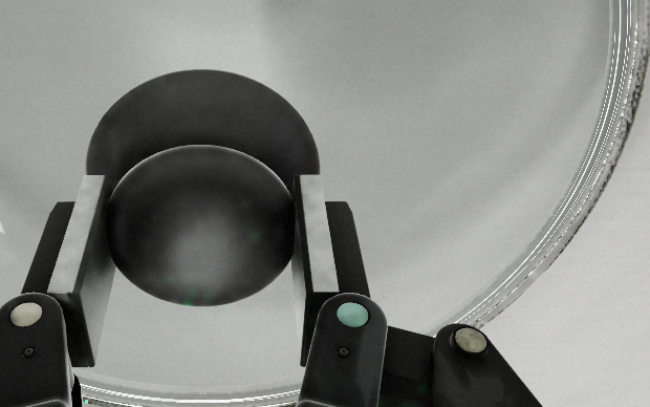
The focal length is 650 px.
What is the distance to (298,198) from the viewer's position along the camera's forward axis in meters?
0.141

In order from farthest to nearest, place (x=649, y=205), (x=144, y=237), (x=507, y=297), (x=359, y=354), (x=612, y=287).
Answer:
(x=612, y=287) > (x=649, y=205) > (x=507, y=297) > (x=144, y=237) > (x=359, y=354)

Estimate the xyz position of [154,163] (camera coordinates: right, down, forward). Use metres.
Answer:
(-0.035, -0.008, 0.131)

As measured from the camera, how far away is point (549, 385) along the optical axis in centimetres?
33.0

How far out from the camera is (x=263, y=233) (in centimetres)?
14.1

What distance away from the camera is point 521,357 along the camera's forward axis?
1.027ft

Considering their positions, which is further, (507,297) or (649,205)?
(649,205)

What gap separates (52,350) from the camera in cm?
10.2

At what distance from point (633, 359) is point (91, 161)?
10.60 inches

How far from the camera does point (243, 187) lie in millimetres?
134

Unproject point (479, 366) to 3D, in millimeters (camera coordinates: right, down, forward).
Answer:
(24, 26, 109)

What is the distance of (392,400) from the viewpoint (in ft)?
0.389

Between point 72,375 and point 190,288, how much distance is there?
0.113 feet

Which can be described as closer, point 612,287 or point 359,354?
point 359,354

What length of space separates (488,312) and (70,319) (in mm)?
153

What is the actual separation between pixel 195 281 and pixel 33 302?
4.2 cm

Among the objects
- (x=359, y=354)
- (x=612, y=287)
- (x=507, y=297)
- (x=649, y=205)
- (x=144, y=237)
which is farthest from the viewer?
(x=612, y=287)

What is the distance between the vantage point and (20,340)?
10.3cm

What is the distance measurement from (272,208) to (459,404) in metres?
0.055

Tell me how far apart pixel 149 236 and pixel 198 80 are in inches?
1.46

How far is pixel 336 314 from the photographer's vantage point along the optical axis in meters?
0.114

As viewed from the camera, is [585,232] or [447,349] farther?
[585,232]

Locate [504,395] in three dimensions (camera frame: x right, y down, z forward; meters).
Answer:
(0.027, 0.029, 0.106)
